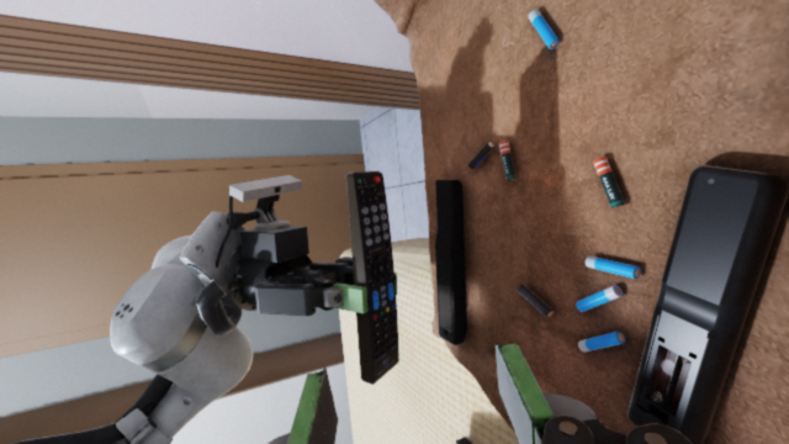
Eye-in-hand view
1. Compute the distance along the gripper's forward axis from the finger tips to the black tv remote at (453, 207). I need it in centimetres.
approximately 36 centimetres
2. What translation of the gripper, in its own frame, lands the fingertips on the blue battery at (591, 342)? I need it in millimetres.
174 millimetres to the right, then 101 millimetres down, then 168 millimetres forward
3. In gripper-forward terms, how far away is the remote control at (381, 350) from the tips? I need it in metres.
approximately 0.19 metres
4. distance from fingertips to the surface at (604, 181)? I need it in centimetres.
approximately 25 centimetres
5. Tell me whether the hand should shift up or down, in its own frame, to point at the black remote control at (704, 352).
down
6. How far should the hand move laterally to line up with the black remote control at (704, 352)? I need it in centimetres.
20 centimetres to the right
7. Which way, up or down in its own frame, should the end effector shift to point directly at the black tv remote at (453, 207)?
down
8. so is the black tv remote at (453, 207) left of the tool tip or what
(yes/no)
no
